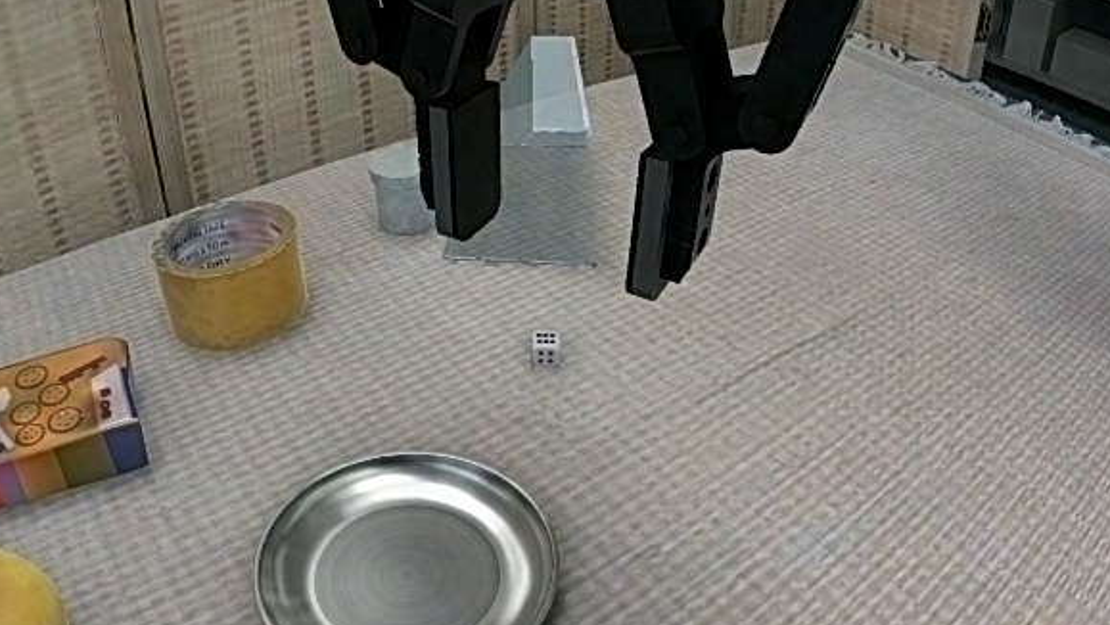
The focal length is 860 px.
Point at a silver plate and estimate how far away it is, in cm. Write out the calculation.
Pixel: (359, 595)
Opposite edges: (253, 572), (559, 572)
Span in pixels = 559 - 253 = 306 px
True span ~ 13.8 cm
Depth = focal length * true span / span in pixels = 860 * 13.8 / 306 = 38.8 cm
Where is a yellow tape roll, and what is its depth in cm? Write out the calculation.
Pixel: (208, 298)
Opposite edges: (159, 287), (302, 263)
Span in pixels = sqrt((302 - 159)**2 + (287 - 263)**2) = 145 px
True span ~ 9.2 cm
Depth = focal length * true span / span in pixels = 860 * 9.2 / 145 = 54.6 cm
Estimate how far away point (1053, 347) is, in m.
0.491
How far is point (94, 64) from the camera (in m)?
0.666
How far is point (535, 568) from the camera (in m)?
0.378
